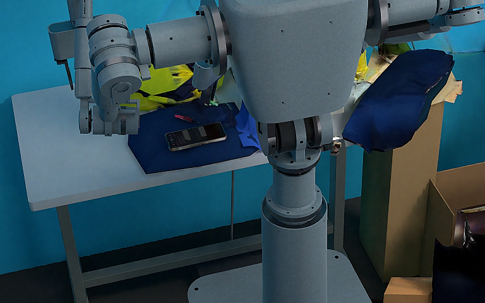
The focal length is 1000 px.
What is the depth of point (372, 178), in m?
3.243
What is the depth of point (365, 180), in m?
3.320
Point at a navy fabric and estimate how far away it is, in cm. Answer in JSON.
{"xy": [393, 118], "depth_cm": 278.8}
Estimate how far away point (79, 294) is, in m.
3.238
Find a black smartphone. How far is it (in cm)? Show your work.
Position in the image: (185, 137)
Edges: (166, 143), (224, 130)
Span in pixels = √((224 − 166)² + (143 − 130)²) = 59 px
Real span ≈ 16.4 cm
Depth = focal length × real span / span in pixels = 1000 × 16.4 / 59 = 278.0 cm
